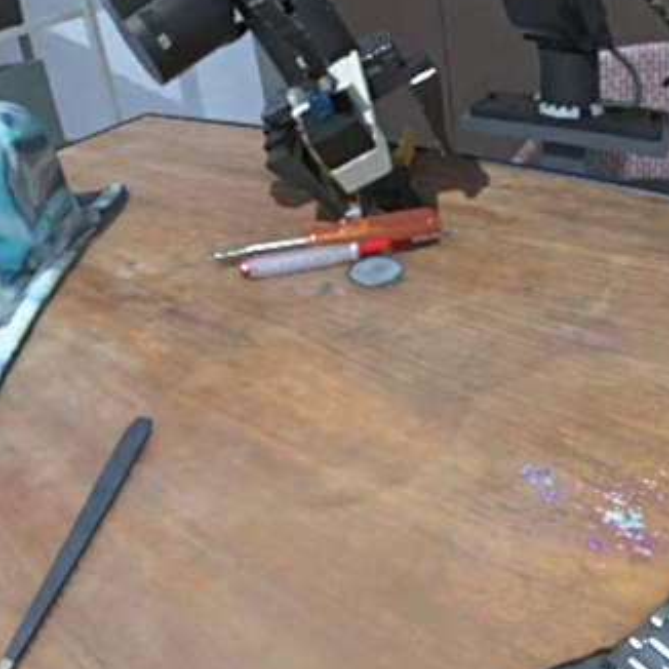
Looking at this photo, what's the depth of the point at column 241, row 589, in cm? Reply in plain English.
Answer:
It's 21.0 centimetres away.
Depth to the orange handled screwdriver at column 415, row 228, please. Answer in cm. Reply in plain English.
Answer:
Its depth is about 40.3 centimetres.
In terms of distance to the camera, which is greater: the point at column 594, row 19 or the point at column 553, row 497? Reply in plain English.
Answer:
Looks like the point at column 594, row 19.
